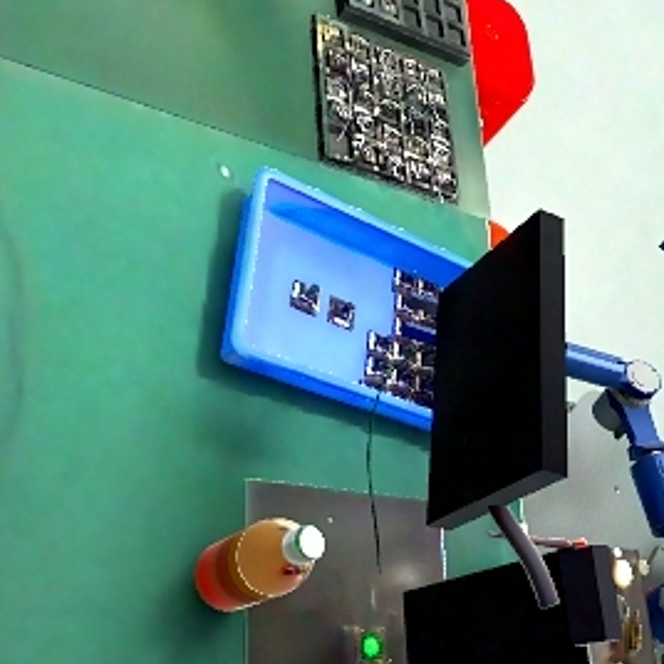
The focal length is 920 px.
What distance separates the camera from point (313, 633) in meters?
0.994

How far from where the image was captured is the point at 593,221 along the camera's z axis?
9.501 feet

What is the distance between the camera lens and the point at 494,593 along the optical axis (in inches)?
32.19

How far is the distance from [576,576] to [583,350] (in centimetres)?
47.3

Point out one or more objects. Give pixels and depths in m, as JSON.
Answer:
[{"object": "blue tray", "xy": [301, 353], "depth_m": 1.126}]

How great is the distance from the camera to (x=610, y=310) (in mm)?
2779

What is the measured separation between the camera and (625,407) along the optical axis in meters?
1.161

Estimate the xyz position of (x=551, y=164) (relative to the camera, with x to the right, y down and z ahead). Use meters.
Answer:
(0.693, -0.519, 2.878)

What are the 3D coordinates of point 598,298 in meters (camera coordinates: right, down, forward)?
(0.816, -0.099, 2.767)

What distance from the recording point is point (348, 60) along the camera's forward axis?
4.442 ft

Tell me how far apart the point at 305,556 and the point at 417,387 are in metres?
0.432

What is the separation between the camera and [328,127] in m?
1.283

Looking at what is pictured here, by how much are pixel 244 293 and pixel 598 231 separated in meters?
2.097

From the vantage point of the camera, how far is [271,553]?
32.58 inches

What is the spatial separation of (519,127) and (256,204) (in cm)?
194.0
